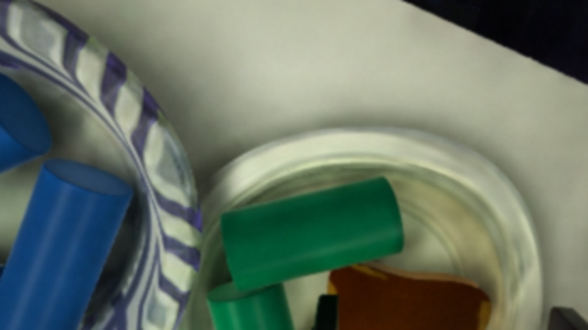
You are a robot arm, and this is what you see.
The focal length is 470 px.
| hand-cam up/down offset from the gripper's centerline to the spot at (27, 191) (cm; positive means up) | 4.1 |
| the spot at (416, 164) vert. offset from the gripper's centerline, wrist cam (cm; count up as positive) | 5.3 |
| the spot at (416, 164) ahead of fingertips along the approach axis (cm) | 1.1 |
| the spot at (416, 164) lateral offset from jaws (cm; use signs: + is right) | -0.8 |
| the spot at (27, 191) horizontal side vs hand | left |
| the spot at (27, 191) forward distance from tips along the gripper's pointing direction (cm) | 1.2 |
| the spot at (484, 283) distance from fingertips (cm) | 3.4 |
